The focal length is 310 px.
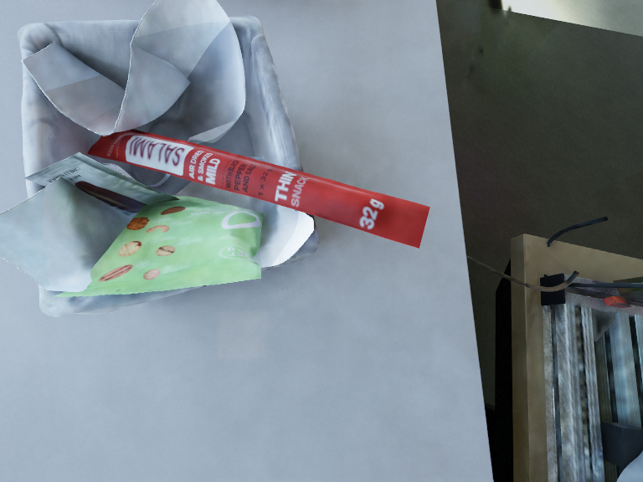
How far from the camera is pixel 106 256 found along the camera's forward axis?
0.180 meters

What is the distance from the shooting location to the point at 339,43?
345 mm

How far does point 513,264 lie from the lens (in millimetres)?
427

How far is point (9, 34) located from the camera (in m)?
0.301

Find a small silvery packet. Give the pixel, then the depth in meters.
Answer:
(141, 194), 0.205 meters

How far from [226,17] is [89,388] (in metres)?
0.274

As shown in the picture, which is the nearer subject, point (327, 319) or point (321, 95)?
point (327, 319)

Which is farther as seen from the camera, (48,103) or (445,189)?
(445,189)

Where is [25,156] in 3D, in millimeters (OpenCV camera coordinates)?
(-163, -47, 188)

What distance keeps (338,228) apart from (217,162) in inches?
5.00

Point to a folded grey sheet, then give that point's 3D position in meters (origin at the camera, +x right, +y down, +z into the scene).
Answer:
(177,78), at (-0.104, -0.121, 0.241)

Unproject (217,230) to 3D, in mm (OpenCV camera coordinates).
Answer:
(-57, -6, 180)

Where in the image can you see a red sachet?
(253,179)

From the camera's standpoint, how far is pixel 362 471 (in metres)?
0.243

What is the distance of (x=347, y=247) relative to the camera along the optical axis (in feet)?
0.943

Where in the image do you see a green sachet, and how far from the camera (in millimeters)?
[186, 248], 174 millimeters

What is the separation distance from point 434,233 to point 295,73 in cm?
21.9

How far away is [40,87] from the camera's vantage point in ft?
0.648

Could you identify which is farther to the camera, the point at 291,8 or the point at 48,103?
the point at 291,8

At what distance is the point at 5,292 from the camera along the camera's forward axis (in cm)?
24.9

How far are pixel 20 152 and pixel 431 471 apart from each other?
424mm
